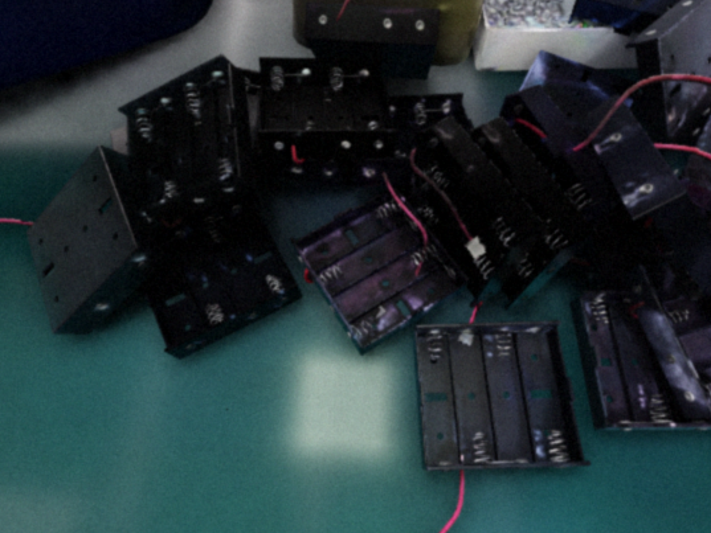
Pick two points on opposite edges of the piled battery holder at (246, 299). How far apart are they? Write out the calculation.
Real span ≈ 6.5 cm
Edges: (148, 305), (275, 242)
Span in pixels = √((275 - 148)² + (305 - 242)²) = 142 px
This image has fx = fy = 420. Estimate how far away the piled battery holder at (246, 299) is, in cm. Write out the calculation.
Depth = focal length × real span / span in pixels = 420 × 6.5 / 142 = 19.2 cm
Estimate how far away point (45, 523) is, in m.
0.17
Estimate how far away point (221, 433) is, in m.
0.18
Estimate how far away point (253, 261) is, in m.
0.21
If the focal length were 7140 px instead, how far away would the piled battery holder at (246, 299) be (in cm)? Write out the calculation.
Depth = focal length × real span / span in pixels = 7140 × 6.5 / 142 = 326.8 cm
